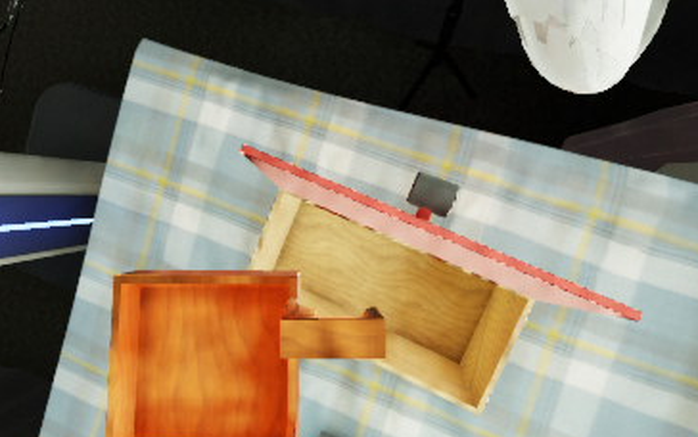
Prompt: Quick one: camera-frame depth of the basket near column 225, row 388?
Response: about 12.5 cm

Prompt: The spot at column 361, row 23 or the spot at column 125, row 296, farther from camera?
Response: the spot at column 361, row 23

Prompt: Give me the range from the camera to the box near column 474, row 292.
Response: about 29.3 cm

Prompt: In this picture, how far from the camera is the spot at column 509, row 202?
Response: about 29.2 cm

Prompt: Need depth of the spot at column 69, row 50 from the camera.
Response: about 111.6 cm

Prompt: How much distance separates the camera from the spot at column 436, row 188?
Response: about 16.2 cm

